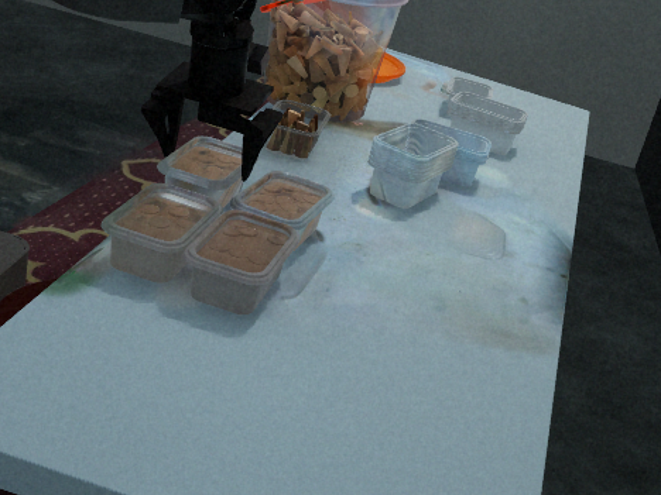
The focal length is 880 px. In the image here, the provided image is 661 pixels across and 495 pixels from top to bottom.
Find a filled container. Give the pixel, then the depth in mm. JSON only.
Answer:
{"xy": [229, 258], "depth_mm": 769}

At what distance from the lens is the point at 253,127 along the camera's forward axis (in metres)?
0.865

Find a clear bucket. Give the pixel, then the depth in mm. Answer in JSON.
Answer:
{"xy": [369, 21], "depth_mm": 1182}

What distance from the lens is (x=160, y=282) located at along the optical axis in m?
0.790

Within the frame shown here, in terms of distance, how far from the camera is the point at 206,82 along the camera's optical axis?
85.3 cm

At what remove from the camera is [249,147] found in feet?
2.890

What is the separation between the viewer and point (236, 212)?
842 mm

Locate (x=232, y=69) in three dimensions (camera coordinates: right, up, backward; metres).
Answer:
(-0.100, 0.176, -0.848)

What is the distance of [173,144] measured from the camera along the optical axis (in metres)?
0.943

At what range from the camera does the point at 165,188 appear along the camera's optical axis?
0.860m

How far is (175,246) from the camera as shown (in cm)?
76.6
